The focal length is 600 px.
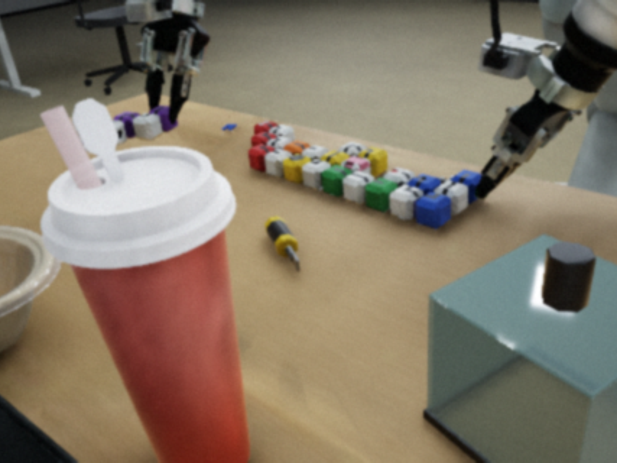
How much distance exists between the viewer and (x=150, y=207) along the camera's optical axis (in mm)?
248

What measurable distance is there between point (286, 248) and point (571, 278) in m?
0.300

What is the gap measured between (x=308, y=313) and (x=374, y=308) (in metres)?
0.055

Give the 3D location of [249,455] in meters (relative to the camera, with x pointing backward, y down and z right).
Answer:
(-0.365, 0.137, -0.036)

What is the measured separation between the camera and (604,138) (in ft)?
4.357

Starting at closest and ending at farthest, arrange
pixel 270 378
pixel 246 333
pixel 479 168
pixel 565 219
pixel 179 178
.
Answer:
pixel 179 178
pixel 270 378
pixel 246 333
pixel 565 219
pixel 479 168

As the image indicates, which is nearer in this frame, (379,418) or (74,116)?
(74,116)

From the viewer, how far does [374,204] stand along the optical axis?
0.629 metres

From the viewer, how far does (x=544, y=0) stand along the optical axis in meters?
1.003

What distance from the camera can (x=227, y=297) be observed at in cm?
30.2

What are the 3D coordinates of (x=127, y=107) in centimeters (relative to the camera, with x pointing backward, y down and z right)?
(-106.8, -22.3, -32.6)

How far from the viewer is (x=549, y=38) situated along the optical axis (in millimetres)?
1053

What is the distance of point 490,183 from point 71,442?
17.21 inches

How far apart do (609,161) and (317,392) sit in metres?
1.138

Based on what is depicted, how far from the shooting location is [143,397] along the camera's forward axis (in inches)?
12.03

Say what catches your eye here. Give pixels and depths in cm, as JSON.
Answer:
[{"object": "green white blocks", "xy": [331, 177], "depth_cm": 66.2}, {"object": "yellow white blocks", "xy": [374, 158], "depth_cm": 69.6}, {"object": "purple white blocks", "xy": [127, 129], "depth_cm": 75.3}, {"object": "cup lid", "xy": [161, 222], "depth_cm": 25.2}, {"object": "drinking straw", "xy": [64, 141], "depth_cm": 27.1}, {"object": "screwdriver", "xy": [288, 242], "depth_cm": 56.2}]

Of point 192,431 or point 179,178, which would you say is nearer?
point 179,178

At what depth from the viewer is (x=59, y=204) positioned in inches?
10.11
